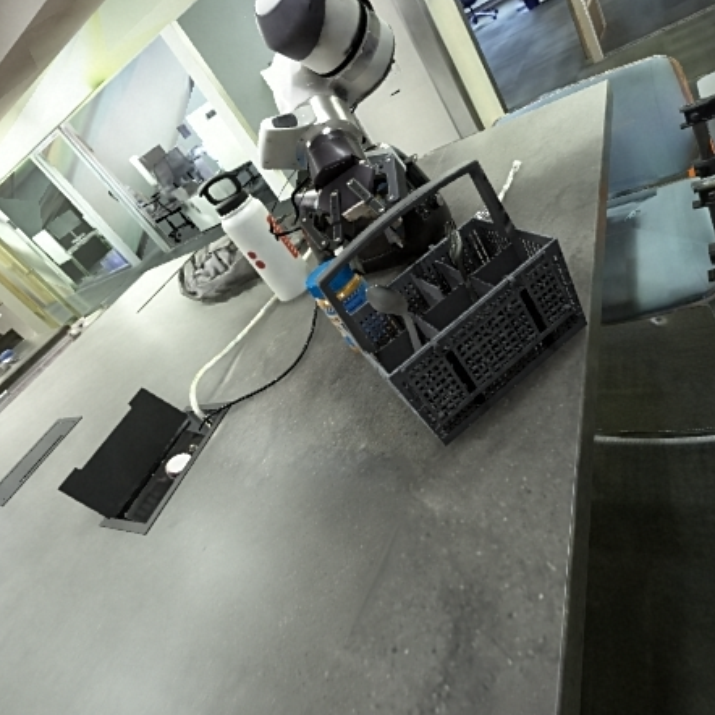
Looking through the camera, the white water bottle seen at (277, 269) is about 0.976 m away.
Between pixel (232, 712) and pixel (164, 393), the lens is nearest to pixel (232, 712).
Pixel (625, 78) has a depth from the camera of 1.118 m.
